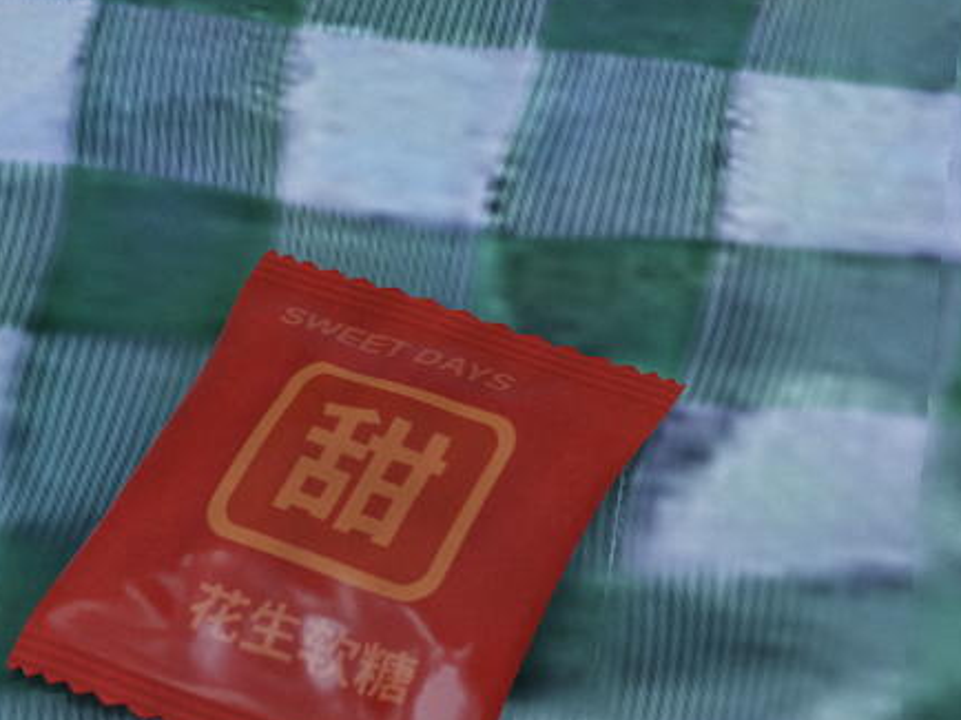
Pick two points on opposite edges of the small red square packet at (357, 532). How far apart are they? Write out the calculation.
True size ≈ 5.3 cm
Opposite edges: (161, 428), (537, 628)
Size in pixels = √((537 − 161)² + (628 − 428)²) = 426 px
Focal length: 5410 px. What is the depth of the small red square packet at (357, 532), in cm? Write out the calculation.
Depth = focal length × true size / size in pixels = 5410 × 5.3 / 426 = 67.3 cm
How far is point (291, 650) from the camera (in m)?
0.624
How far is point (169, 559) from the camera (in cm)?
62.9
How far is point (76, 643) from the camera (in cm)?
62.6
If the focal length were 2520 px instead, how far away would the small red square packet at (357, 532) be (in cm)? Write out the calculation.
Depth = focal length × true size / size in pixels = 2520 × 5.3 / 426 = 31.4 cm
